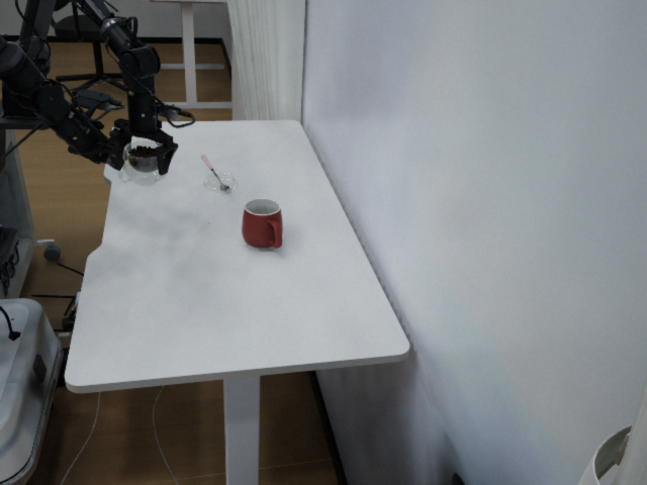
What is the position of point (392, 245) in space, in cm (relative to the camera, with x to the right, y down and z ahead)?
(14.1, 0.5, 127.4)

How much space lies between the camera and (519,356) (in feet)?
2.632

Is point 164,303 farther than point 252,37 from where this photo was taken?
No

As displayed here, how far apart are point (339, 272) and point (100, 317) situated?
0.493 m

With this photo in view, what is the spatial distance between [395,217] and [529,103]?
0.524m

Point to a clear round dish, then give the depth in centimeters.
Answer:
(216,187), 162.3 centimeters

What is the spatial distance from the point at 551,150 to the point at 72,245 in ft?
8.060

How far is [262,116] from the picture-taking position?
7.474ft

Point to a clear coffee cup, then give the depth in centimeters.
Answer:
(151, 177), 135.8 centimeters

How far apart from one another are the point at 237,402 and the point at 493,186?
0.702 metres

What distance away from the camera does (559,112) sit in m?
0.687

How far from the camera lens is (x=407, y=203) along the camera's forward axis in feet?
3.849

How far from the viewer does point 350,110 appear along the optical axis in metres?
1.535

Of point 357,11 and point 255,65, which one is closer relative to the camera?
point 357,11

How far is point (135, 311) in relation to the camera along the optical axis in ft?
3.921

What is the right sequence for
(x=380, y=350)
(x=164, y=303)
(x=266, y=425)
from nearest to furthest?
(x=380, y=350) < (x=164, y=303) < (x=266, y=425)

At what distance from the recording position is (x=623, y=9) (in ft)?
1.903

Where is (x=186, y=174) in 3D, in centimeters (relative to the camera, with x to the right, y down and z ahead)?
(-37.7, -18.8, 172.2)

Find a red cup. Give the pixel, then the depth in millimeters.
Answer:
(269, 230), 1382 millimeters

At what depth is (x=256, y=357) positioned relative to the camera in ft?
3.632
